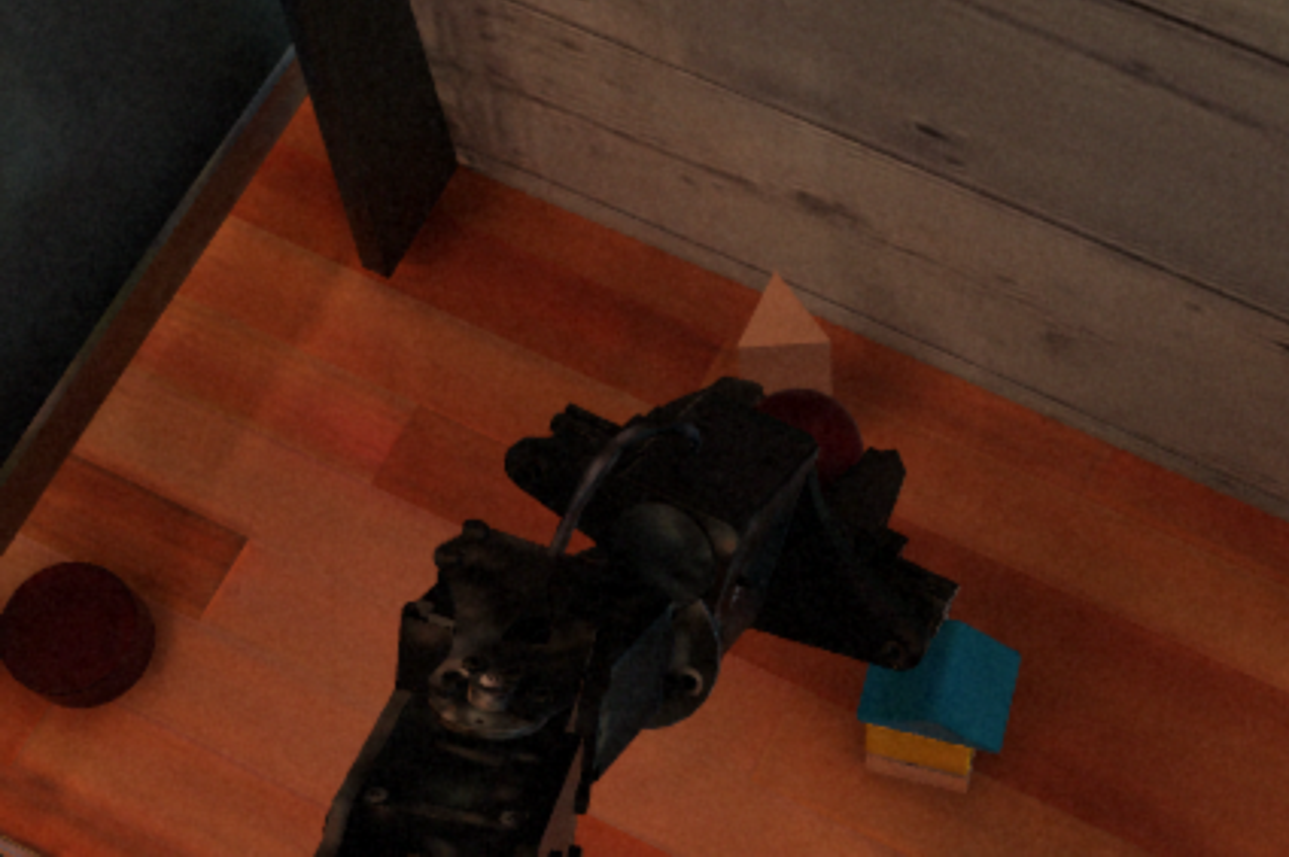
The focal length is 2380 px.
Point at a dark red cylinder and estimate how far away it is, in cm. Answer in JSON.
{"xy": [104, 621], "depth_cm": 68.2}
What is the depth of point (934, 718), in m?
0.617
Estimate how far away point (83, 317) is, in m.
0.818
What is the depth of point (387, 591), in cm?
70.1
